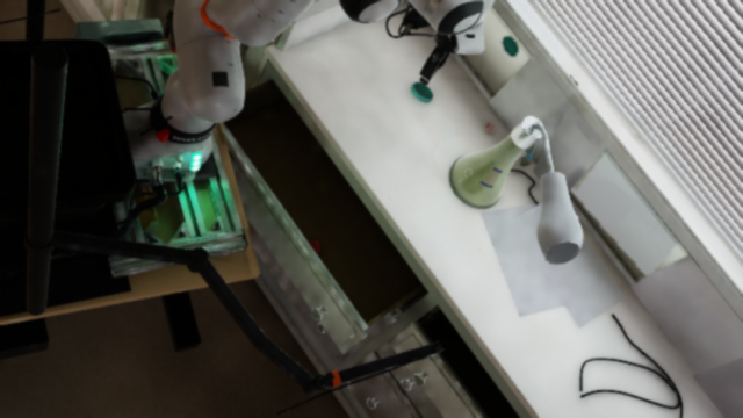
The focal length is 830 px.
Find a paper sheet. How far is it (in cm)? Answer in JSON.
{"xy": [532, 296], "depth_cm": 188.9}
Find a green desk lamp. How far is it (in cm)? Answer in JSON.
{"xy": [561, 229], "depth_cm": 155.8}
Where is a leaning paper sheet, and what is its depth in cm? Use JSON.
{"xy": [514, 96], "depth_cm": 201.7}
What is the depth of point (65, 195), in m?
1.441
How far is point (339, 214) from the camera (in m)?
2.077
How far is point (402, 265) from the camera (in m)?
2.081
